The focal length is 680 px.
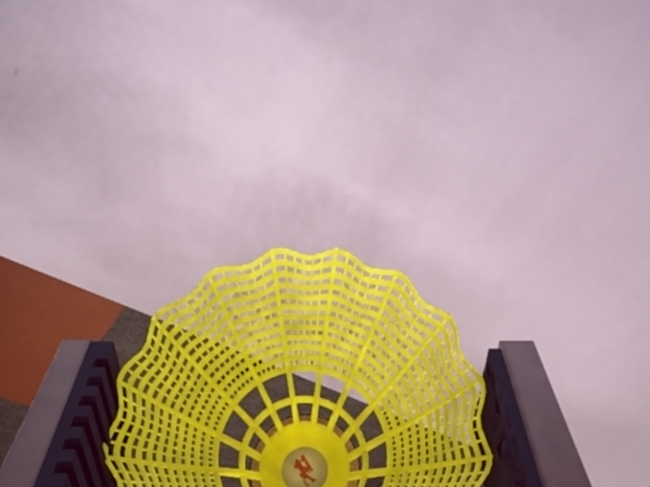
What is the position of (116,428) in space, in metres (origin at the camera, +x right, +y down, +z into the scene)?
(-0.036, 0.032, 0.118)

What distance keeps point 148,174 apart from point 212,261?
1.84 inches

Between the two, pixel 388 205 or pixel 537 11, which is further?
pixel 388 205

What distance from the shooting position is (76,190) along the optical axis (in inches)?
9.56

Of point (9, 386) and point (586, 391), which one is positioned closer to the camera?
point (586, 391)

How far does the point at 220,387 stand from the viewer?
0.473ft

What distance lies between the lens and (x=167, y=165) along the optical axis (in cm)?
23.8

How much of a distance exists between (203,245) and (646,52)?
6.68 inches

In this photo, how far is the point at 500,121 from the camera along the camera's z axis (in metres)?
0.233

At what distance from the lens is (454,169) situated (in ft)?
0.806

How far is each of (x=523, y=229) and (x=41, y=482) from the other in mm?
212

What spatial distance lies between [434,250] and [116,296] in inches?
5.16

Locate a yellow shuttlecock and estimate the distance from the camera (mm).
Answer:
(307,444), 167 mm

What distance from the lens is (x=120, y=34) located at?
20.5 cm

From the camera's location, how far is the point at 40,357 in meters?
0.849

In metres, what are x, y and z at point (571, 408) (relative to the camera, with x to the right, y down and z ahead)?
(0.126, 0.084, 0.349)

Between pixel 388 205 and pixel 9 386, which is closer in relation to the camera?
pixel 388 205

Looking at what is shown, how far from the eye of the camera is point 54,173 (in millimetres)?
237
